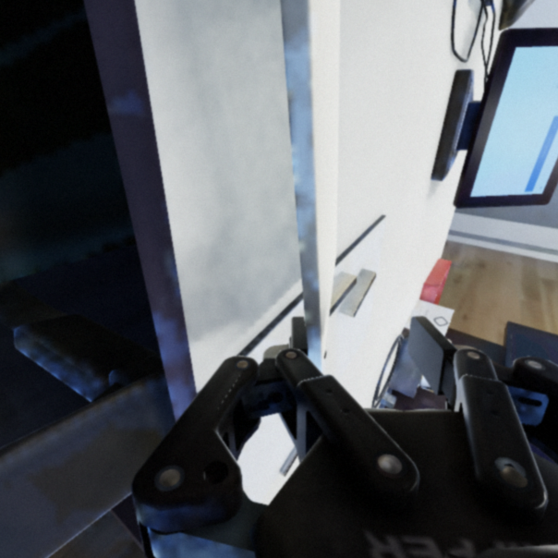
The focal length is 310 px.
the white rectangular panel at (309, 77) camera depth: 9 cm
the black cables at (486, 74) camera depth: 59 cm
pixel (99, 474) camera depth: 20 cm
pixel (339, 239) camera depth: 28 cm
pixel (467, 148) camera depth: 54 cm
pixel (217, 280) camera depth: 16 cm
